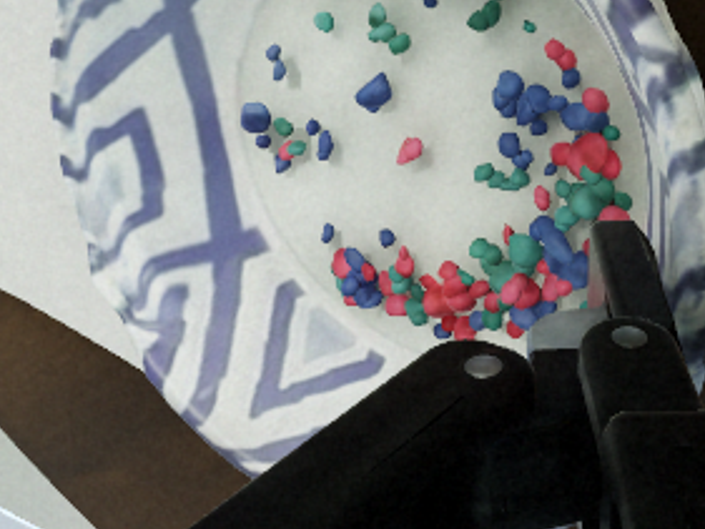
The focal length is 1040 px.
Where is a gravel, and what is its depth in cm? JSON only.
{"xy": [355, 264], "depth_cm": 23.8}
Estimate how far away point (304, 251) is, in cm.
25.2
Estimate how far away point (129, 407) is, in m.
0.313
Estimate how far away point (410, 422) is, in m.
0.110
